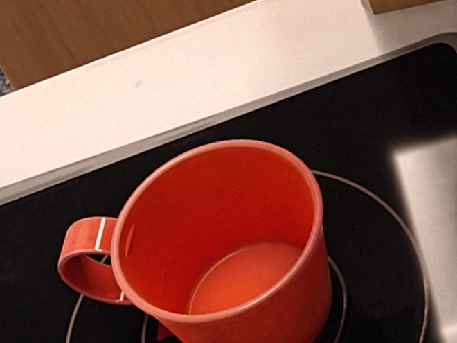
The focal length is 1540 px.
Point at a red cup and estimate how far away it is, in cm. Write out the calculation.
Location: (176, 242)
Opposite edges: (132, 194), (331, 302)
Span in pixels = √((331 - 132)² + (302 - 194)²) = 226 px
True span ≈ 6.2 cm
Distance from the camera = focal length · true span / span in pixels = 1540 · 6.2 / 226 = 42.2 cm
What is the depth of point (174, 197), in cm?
43.2
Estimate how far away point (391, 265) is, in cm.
43.0
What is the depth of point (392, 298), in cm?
42.4
